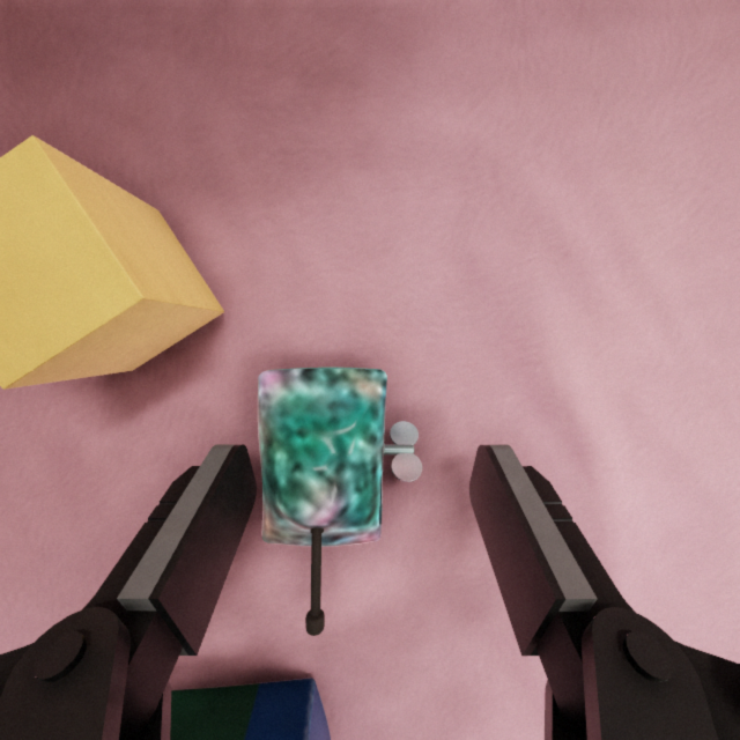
I'm checking: the surface at x=315, y=377 further than 3.8 centimeters from the camera? (Y/N)
Y

I'm checking: the surface at x=238, y=522 further than 3.5 centimeters from the camera? (Y/N)
Y

I'm checking: the surface at x=272, y=402 further than 16 centimeters from the camera? (Y/N)
N

I'm checking: the surface at x=331, y=464 further than 20 centimeters from the camera? (Y/N)
N

I'm checking: the surface at x=96, y=281 further than 10 centimeters from the camera? (Y/N)
N

I'm checking: the surface at x=15, y=371 further than 20 centimeters from the camera? (Y/N)
N

